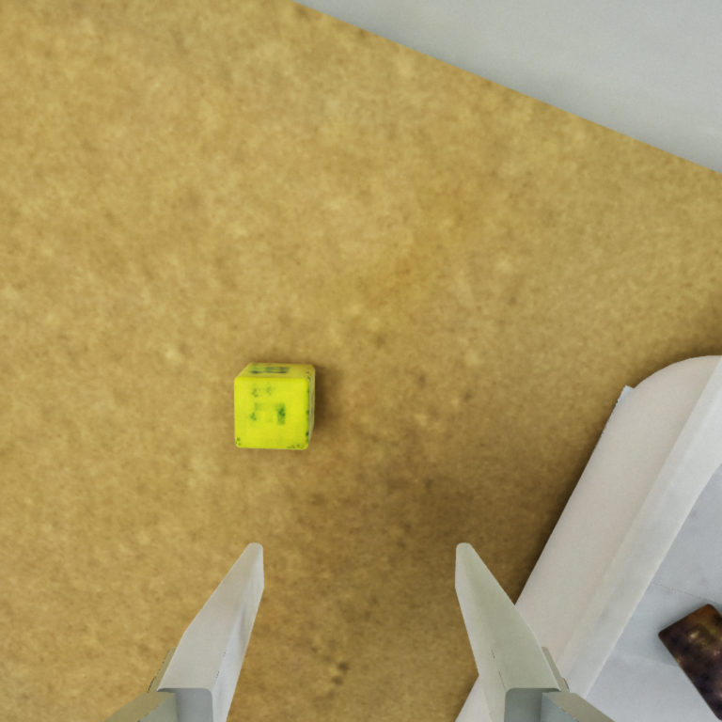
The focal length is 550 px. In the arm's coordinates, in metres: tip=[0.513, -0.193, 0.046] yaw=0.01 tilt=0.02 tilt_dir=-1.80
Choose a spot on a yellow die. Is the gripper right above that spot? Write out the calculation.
Yellow die: at (285, 416)
Spot straight below the gripper: (361, 443)
Error right in the image ≈ -0.036 m
Error up in the image ≈ 0.026 m
Image right, in the arm's axes = (cos(yaw), sin(yaw)) = (cos(0.01), sin(0.01)) = (1.000, 0.010)
Image up, in the arm's axes = (-sin(yaw), cos(yaw)) = (-0.010, 1.000)
Move = error right × image right + error up × image up = -0.036 × (1.000, 0.010) + 0.026 × (-0.010, 1.000) = (-0.036, 0.026) m
Goal = tip + move = (0.513, -0.193) + (-0.036, 0.026) = (0.477, -0.167) m
Distance to move = √((-0.036)² + 0.026²) = 0.044 m
Lined up (within 0.02 m)? 0.044 ≥ 0.02, so no
